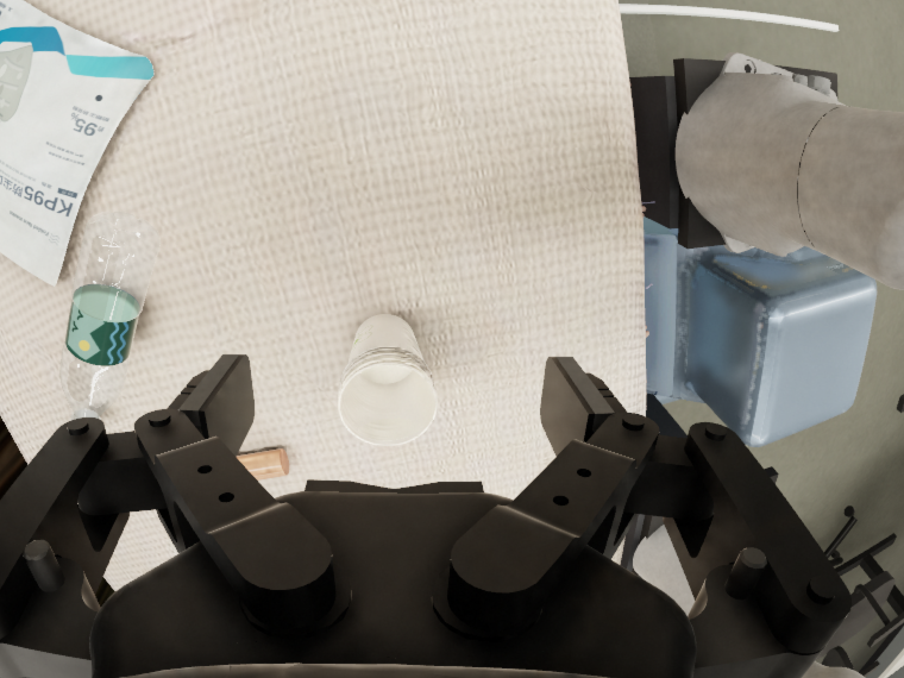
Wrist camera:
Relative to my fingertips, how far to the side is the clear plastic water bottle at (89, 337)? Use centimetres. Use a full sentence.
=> The off-center distance of the clear plastic water bottle at (89, 337) from the gripper centerline is 25.5 centimetres left.
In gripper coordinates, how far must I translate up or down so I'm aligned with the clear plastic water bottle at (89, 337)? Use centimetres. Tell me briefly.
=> It's 6.7 centimetres down.
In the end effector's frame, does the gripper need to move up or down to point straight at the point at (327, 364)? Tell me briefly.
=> You'd move down.
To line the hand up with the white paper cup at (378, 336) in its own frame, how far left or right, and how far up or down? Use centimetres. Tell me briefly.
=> The gripper should go 1.7 centimetres left and 7.2 centimetres down.
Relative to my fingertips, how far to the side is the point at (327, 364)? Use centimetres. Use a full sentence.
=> The off-center distance of the point at (327, 364) from the gripper centerline is 6.6 centimetres left.
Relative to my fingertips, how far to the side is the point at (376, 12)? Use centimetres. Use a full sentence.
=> The off-center distance of the point at (376, 12) from the gripper centerline is 1.9 centimetres left.
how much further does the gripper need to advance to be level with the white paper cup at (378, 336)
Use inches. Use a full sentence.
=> The forward distance from the fingertips along the tool axis to the white paper cup at (378, 336) is 9.1 inches.
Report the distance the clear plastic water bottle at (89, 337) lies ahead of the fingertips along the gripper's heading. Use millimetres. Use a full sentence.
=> The forward offset of the clear plastic water bottle at (89, 337) from the gripper's fingertips along the approach axis is 210 millimetres.
